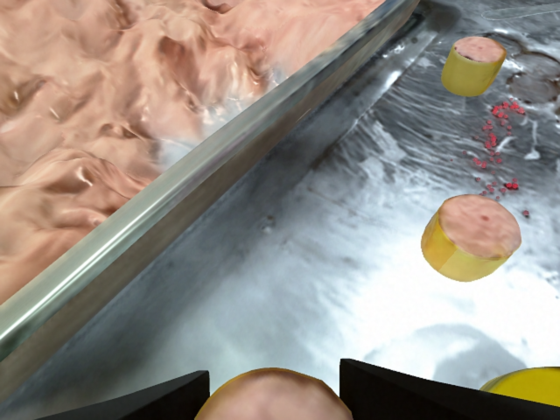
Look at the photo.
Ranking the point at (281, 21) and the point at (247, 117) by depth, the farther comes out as the point at (281, 21).
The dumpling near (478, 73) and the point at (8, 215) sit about 30 cm from each other.
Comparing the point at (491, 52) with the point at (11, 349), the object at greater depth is the point at (491, 52).
